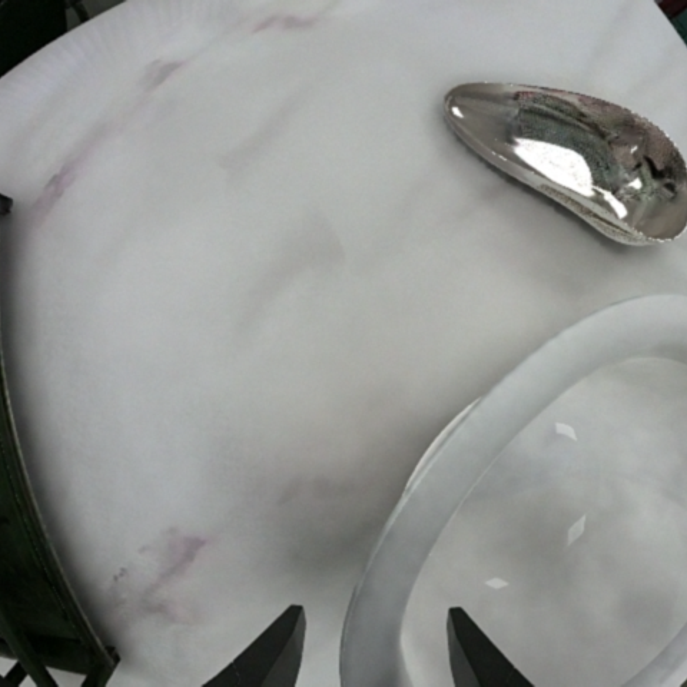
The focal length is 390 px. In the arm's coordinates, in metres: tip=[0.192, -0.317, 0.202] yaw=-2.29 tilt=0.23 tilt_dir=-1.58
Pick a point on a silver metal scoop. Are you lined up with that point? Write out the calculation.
Silver metal scoop: at (507, 122)
Going straight down, the gripper lands at: (349, 502)
Gap right in the picture ~ 0.105 m
Gap up in the picture ~ 0.240 m
Picture right, in the arm's axes = (cos(yaw), sin(yaw)) = (cos(-2.29), sin(-2.29)) = (-0.659, -0.752)
Picture up, in the arm's axes = (-sin(yaw), cos(yaw)) = (0.752, -0.659)
Move = gap right * picture right + gap up * picture up = 0.105 * (-0.659, -0.752) + 0.240 * (0.752, -0.659) = (0.111, -0.237) m
New position = tip + move = (0.192, -0.317) + (0.111, -0.237) = (0.303, -0.554) m
Length of the move = sqrt(0.111**2 + (-0.237)**2) = 0.262 m
Lined up (within 0.02 m)? 0.262 >= 0.02, so no
